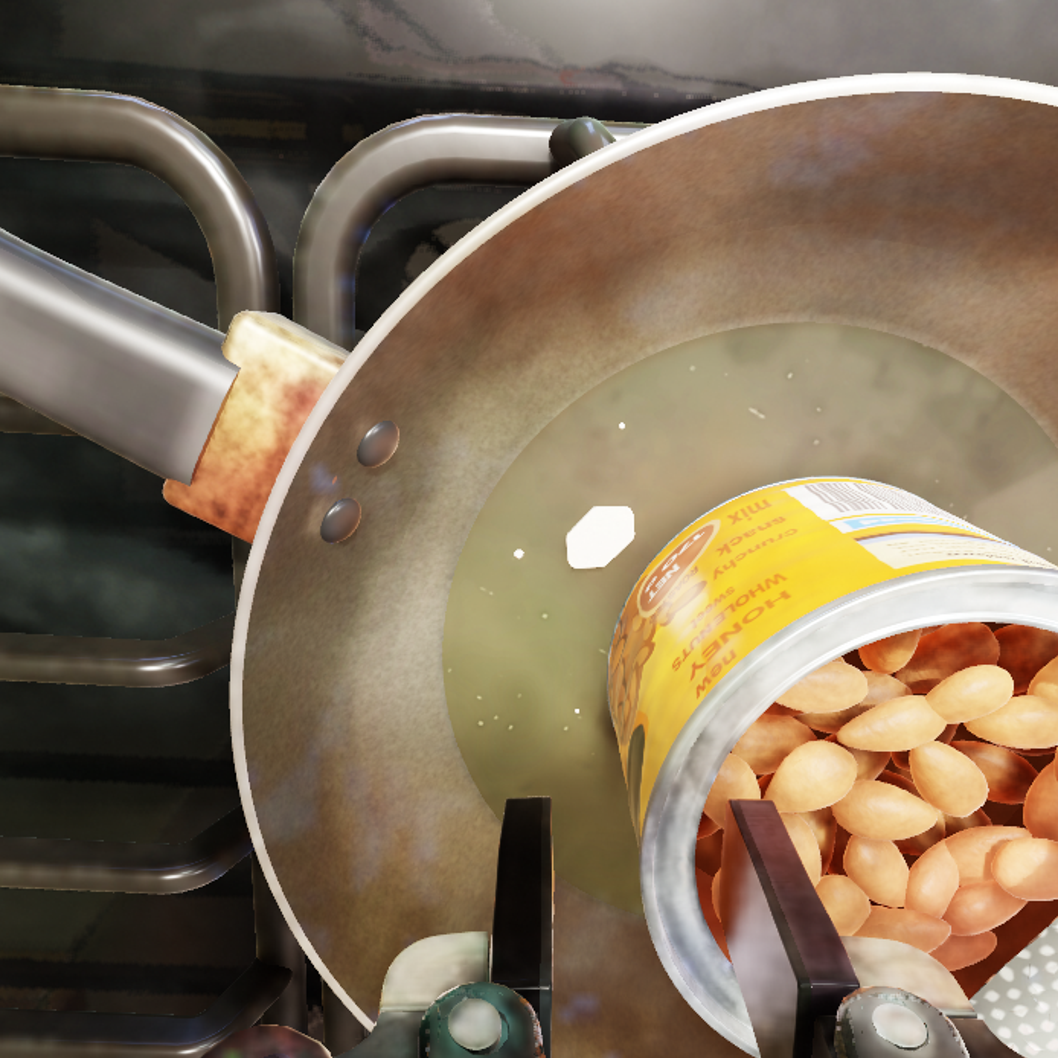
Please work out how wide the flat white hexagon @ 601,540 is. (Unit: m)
0.013 m

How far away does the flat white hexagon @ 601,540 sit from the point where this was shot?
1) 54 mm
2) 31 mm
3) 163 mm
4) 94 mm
3

